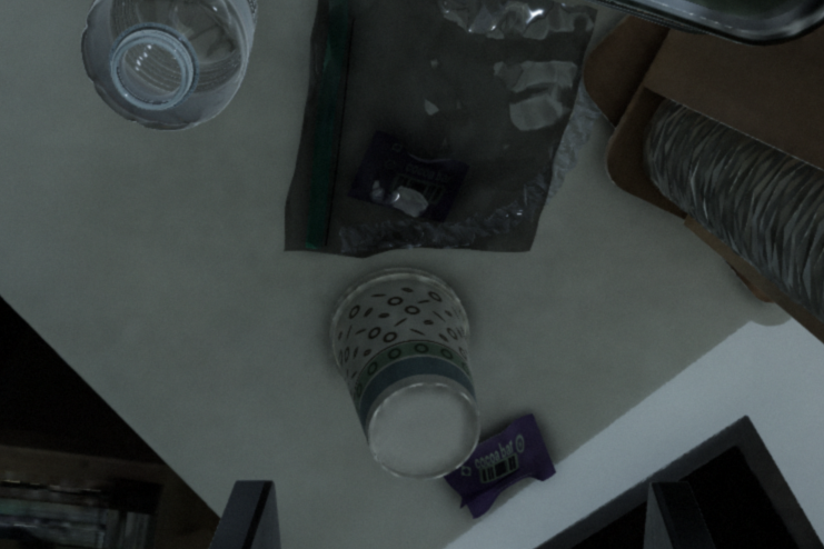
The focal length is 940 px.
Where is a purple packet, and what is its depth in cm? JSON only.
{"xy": [484, 479], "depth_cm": 63.7}
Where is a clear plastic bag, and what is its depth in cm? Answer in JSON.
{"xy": [440, 153], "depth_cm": 53.5}
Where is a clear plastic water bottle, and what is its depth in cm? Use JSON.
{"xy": [168, 72], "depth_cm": 47.0}
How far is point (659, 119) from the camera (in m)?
0.534
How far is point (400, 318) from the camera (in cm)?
53.4
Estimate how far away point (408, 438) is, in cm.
49.5
